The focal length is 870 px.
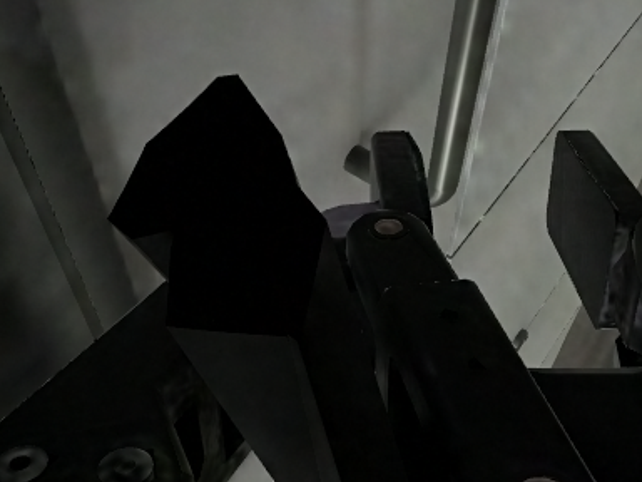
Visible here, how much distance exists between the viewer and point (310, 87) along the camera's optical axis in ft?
0.616

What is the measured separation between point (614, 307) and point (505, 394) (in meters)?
0.063

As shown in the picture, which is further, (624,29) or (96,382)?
(624,29)

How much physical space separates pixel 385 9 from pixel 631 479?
13.7 cm

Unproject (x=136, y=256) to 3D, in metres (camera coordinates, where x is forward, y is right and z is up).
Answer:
(0.163, -0.035, -0.003)

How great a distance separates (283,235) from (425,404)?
0.225 feet

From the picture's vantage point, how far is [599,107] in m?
0.521

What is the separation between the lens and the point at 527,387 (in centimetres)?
8.8

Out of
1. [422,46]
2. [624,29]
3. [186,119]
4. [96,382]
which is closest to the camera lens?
[186,119]

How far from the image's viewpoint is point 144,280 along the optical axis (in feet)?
0.560

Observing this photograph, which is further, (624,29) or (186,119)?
(624,29)

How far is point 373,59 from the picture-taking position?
0.683 feet

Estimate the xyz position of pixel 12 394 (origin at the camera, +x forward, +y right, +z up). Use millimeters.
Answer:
(134, -47, -23)

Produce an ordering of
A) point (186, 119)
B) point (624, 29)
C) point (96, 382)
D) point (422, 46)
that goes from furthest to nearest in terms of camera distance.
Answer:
point (624, 29), point (422, 46), point (96, 382), point (186, 119)

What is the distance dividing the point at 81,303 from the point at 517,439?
80mm

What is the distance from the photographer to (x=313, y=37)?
17.7 cm

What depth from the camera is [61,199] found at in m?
0.159

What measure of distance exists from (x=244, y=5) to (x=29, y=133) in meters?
0.043

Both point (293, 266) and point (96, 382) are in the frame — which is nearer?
point (293, 266)

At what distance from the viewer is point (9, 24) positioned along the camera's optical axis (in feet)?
0.392

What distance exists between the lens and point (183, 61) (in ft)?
0.470

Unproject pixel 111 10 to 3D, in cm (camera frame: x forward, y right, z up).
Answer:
(12.2, -3.0, 3.3)

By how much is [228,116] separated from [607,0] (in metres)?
0.406
